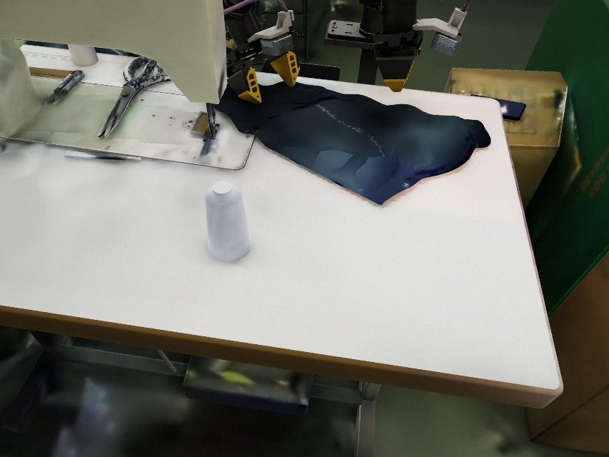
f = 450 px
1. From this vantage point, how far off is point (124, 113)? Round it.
Approximately 79 cm
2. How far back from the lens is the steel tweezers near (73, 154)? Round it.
Approximately 71 cm
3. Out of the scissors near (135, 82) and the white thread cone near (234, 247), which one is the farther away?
The scissors
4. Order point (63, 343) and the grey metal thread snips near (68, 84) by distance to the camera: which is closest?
The grey metal thread snips near (68, 84)
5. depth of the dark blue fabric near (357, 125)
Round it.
Approximately 79 cm
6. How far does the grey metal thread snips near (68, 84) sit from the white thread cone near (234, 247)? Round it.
Approximately 52 cm
